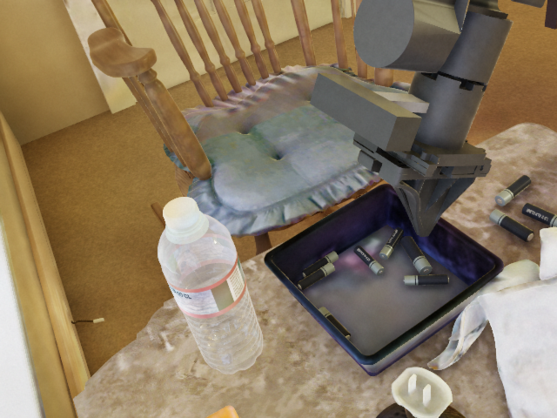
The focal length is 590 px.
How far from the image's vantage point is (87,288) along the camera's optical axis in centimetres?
151.6

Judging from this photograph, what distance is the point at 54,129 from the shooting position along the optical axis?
84.21 inches

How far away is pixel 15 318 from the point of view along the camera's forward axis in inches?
28.95

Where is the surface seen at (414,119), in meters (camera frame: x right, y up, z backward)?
(0.093, 0.061, -0.402)

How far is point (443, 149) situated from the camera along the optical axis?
466mm

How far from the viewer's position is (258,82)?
1224 mm

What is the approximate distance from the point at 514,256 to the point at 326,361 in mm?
229

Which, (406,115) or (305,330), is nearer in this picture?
(406,115)

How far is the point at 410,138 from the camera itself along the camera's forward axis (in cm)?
41.0

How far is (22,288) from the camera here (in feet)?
3.69

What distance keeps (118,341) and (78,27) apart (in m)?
1.12

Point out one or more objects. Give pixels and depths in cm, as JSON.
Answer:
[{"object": "battery", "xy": [414, 252], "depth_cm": 61.7}, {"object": "clear plastic bottle", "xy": [225, 319], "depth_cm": 51.2}, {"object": "rocking chair", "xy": [165, 117], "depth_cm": 89.5}]

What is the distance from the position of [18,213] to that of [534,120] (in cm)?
143.8

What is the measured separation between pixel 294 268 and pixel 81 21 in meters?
1.63

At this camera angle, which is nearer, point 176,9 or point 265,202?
point 265,202

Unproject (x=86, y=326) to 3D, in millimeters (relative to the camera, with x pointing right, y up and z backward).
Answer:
(-463, -282, -1422)

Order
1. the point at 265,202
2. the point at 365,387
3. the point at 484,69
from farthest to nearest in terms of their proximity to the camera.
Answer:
the point at 265,202 → the point at 365,387 → the point at 484,69

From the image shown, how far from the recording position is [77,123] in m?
2.17
